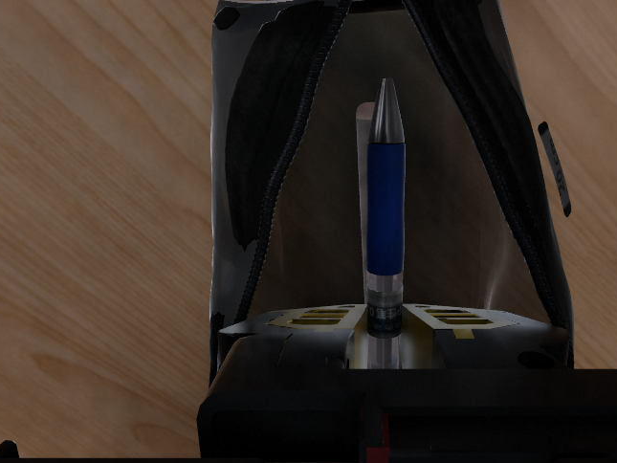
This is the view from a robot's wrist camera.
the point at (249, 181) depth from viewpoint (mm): 104
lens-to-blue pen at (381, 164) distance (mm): 126
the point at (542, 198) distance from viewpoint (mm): 97
